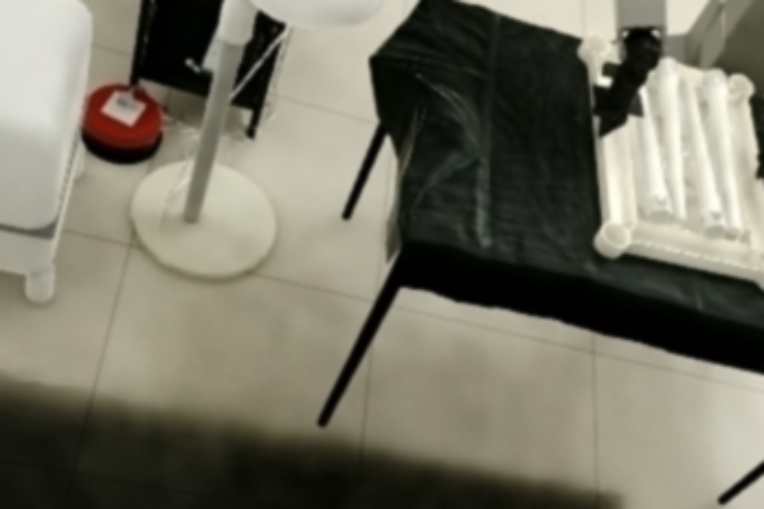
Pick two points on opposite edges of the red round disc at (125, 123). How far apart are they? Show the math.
Actual size ≈ 19.8 cm
Edge pixels: (101, 159), (147, 94)
Size in pixels = √((147 - 101)² + (159 - 94)²) = 80 px
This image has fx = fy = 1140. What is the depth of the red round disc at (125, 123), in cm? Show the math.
Depth = focal length × actual size / size in pixels = 1140 × 19.8 / 80 = 282.1 cm
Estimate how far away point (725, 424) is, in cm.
308.8
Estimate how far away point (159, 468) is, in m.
2.442
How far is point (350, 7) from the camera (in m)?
2.149
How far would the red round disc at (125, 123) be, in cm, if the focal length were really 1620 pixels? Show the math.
Depth = focal length × actual size / size in pixels = 1620 × 19.8 / 80 = 400.9 cm
